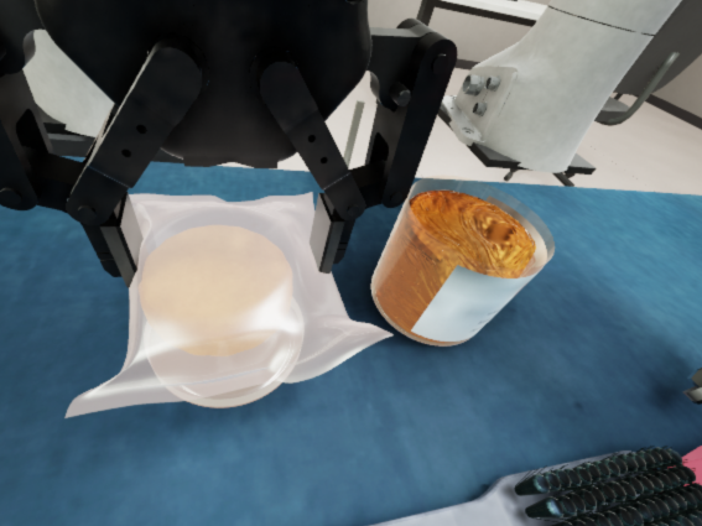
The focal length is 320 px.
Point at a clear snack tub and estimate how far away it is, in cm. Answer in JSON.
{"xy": [433, 239], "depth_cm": 15.2}
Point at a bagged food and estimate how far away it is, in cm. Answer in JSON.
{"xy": [196, 284], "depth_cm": 13.2}
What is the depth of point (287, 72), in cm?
8.3
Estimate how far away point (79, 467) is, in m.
0.13
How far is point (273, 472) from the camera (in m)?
0.14
